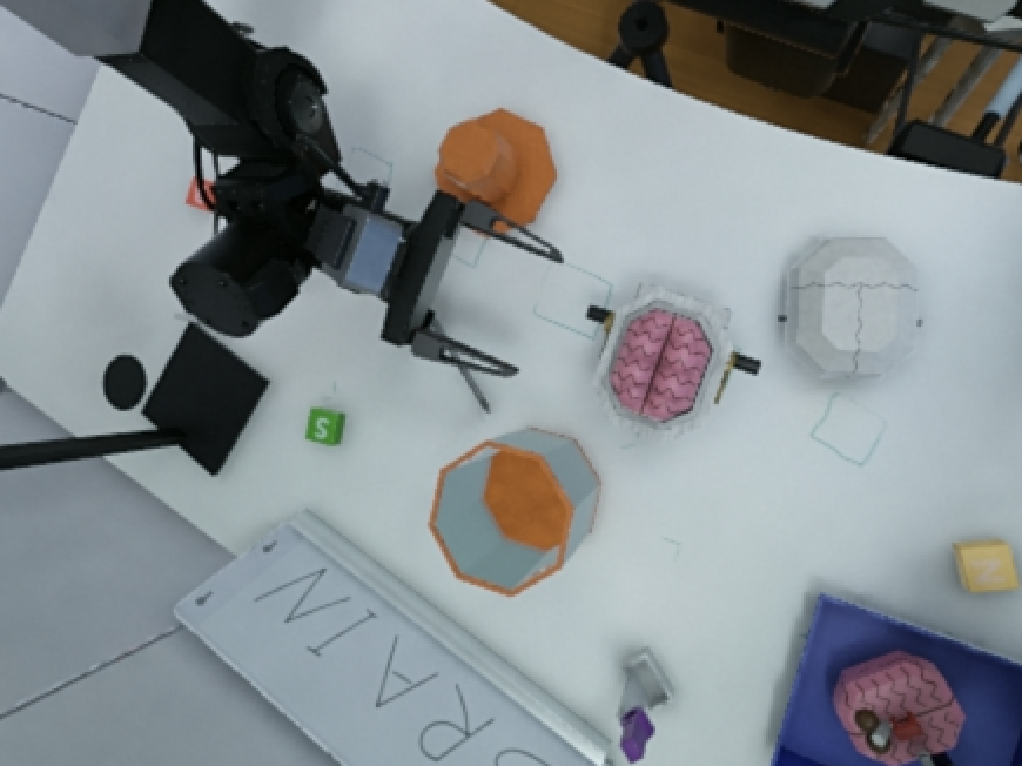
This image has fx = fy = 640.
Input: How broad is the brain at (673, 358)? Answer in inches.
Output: About 2.2 inches.
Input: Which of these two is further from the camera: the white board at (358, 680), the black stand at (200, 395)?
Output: The black stand.
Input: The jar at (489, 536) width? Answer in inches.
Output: About 5.2 inches.
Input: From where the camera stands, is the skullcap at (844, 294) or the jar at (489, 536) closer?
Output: The skullcap.
